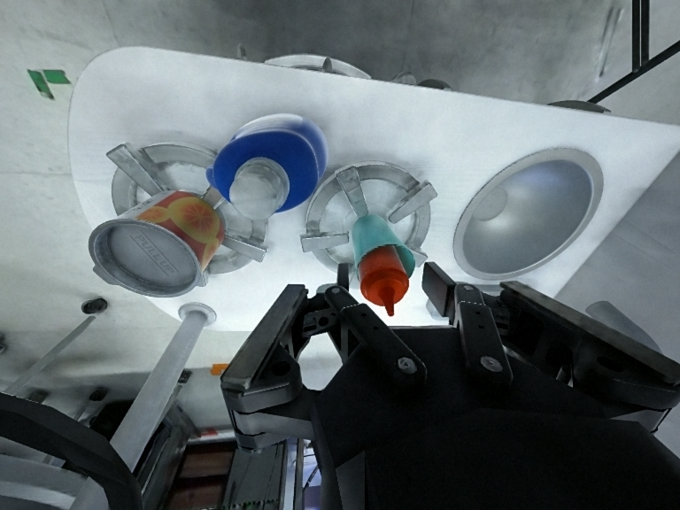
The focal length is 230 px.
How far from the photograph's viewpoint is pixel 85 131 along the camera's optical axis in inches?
7.03

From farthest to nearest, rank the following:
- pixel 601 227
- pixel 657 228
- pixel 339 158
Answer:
pixel 601 227, pixel 657 228, pixel 339 158

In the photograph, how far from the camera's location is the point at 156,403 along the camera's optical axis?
204 millimetres

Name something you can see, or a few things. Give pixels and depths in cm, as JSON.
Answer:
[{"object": "tin can", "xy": [193, 221], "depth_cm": 16.7}, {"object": "blue detergent bottle", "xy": [304, 165], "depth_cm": 11.9}, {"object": "orange-red ketchup bottle", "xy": [382, 290], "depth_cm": 15.4}, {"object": "sink bowl", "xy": [540, 194], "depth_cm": 29.3}]

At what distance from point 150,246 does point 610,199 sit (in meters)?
0.454

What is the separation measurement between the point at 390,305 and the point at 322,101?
16.6cm

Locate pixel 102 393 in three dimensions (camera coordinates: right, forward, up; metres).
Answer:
(-1.146, 1.094, -0.668)

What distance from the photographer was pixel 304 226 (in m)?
0.241

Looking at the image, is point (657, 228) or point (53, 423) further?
point (657, 228)

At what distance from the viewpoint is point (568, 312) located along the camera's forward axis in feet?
0.302

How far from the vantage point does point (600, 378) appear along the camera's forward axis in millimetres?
70

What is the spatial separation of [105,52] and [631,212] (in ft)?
1.711

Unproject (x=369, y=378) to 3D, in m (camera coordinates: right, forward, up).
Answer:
(0.009, 0.072, -0.039)

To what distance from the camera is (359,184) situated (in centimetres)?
19.6

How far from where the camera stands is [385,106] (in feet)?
0.616

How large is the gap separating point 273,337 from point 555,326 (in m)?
0.112

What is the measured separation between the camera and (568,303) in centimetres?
32.6

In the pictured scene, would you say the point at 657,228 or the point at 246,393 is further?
the point at 657,228
